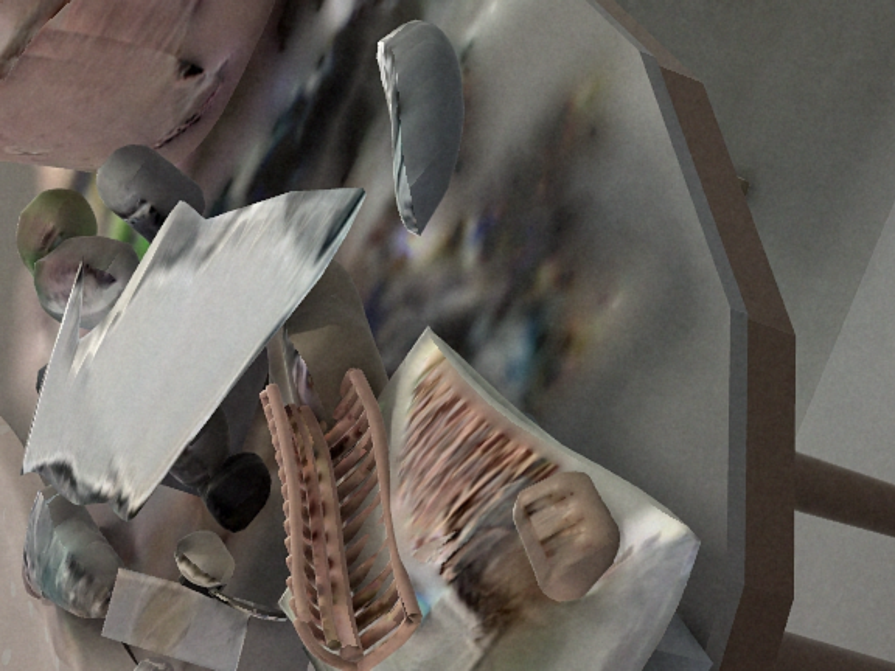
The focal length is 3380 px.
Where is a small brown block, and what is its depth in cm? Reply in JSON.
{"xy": [567, 566], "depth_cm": 126.8}
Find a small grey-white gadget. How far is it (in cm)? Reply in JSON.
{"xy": [199, 572], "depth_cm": 145.9}
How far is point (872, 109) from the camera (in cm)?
247.1
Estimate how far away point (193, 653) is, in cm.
149.3
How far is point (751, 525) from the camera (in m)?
1.33
